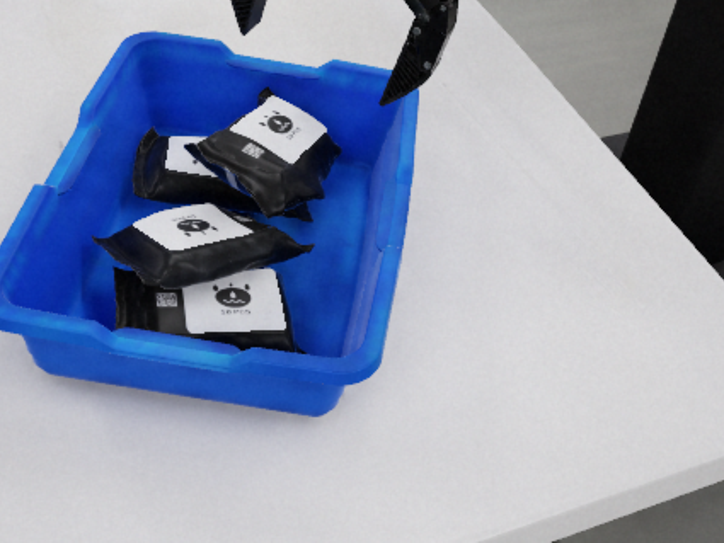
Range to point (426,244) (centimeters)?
73.8 cm.
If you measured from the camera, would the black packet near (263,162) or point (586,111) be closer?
The black packet near (263,162).
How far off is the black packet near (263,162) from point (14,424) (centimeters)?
24.1 cm.
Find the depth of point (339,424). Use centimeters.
60.6 cm.
